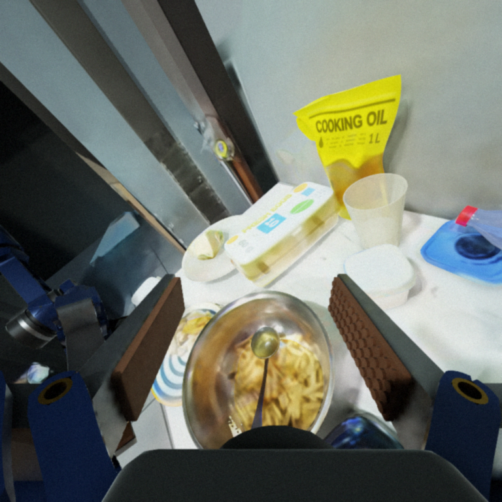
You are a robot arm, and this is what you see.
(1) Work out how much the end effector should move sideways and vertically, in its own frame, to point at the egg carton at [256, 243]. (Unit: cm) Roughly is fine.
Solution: Right by 1cm and down by 9cm.
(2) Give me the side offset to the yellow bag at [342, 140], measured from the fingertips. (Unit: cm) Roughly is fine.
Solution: Right by 14cm.
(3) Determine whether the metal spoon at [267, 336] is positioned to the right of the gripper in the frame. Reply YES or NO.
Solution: YES.
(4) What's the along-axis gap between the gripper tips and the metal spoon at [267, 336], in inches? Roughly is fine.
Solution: Approximately 7in.
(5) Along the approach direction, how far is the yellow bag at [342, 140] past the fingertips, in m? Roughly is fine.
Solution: Approximately 0.29m.
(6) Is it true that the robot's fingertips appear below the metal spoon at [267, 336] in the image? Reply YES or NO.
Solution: NO.
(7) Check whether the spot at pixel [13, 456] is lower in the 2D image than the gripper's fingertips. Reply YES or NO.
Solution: YES.
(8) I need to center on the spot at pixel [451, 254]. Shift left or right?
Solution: Right.
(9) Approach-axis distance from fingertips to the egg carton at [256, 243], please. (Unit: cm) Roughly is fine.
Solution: Approximately 29cm.
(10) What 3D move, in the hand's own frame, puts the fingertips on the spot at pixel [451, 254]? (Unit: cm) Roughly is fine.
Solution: Right by 31cm, down by 8cm and forward by 20cm.
